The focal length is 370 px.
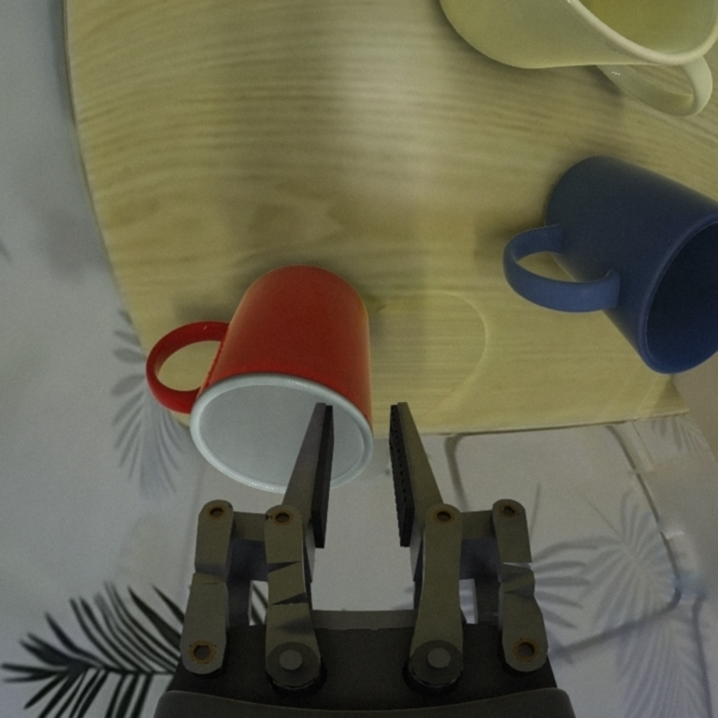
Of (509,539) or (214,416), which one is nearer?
(509,539)

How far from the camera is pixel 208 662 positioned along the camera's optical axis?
5.3 cm

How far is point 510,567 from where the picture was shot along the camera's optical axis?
0.076 meters

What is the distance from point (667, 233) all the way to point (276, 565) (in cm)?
16.2

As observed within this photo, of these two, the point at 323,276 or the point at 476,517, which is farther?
the point at 323,276

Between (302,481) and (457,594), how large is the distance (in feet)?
0.200

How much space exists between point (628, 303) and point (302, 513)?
5.48 inches

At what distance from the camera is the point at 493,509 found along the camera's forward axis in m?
0.095

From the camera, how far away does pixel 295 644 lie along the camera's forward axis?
0.059 meters

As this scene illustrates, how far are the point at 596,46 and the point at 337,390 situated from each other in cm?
14.5

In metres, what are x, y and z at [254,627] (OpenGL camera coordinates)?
(-0.023, -0.061, -0.066)

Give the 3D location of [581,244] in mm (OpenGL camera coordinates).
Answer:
(103, 53, -146)

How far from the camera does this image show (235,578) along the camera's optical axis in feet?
0.327

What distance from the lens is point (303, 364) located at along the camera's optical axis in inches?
5.34

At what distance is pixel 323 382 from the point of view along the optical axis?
13.3 cm

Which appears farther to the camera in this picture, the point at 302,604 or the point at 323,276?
the point at 323,276

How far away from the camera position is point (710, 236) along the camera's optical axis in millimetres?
116
